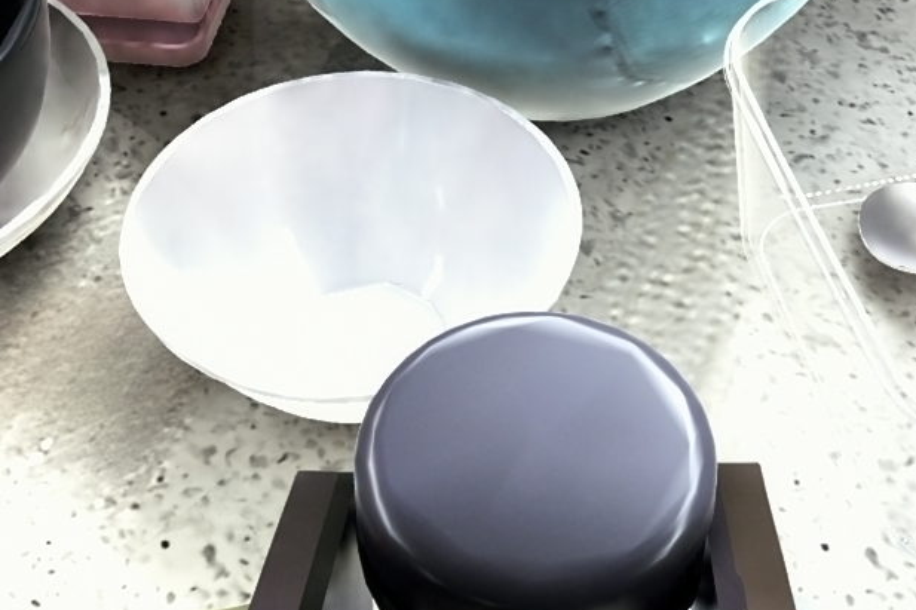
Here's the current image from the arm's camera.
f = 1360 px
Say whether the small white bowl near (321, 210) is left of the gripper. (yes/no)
Yes
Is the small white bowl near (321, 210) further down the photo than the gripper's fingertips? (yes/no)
No
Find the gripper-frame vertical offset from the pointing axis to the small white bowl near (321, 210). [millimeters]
50 mm down
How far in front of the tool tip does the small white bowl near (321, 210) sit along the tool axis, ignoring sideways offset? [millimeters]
Around 281 mm
